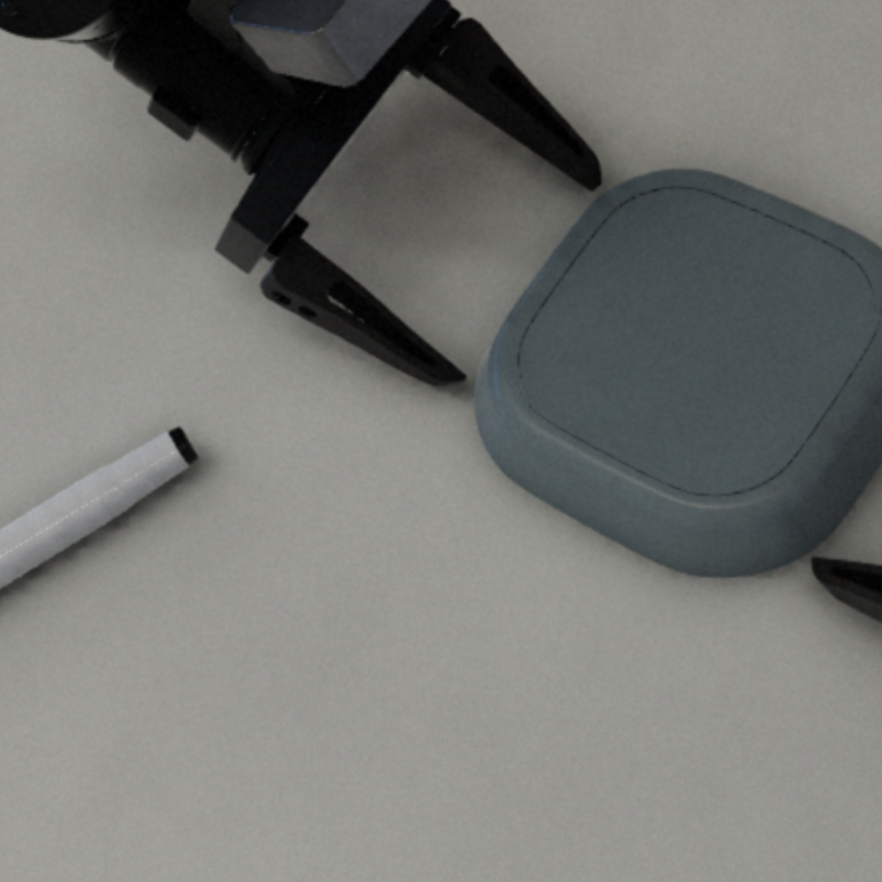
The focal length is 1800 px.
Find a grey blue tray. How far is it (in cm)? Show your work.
Location: (697, 335)
Edges: (539, 270), (875, 471)
Size in the image = sqrt((875 - 539)**2 + (471 - 270)**2) = 392 px
True size ~ 12.4 cm
Depth = focal length * true size / size in the image = 1800 * 12.4 / 392 = 56.9 cm
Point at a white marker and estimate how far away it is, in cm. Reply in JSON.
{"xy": [54, 530], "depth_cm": 61.3}
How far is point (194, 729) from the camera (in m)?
0.58
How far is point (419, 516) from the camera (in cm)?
59.4
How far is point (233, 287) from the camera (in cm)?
65.9
